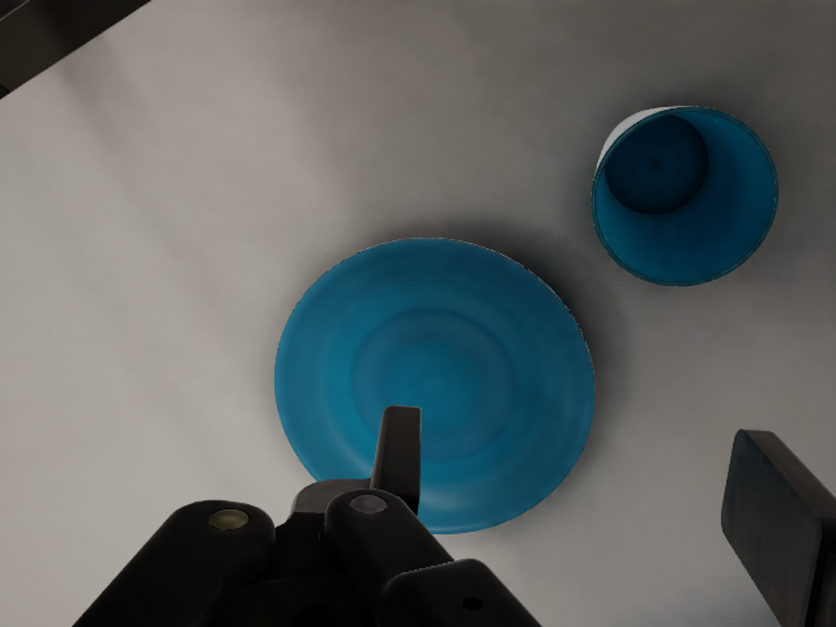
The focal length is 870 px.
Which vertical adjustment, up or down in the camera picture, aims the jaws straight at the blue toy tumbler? Up
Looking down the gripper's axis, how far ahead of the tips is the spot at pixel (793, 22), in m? 0.087 m
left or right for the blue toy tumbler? Right
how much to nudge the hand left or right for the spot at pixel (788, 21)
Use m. Right: 0.068 m
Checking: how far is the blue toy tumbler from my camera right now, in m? 0.246 m
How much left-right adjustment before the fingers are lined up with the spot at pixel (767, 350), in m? Right: 0.074 m
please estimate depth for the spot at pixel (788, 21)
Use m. 0.231 m
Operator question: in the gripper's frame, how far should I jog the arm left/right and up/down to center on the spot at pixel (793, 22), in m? Right: 0.069 m and up: 0.082 m
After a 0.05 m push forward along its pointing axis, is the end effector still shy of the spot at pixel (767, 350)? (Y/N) Y
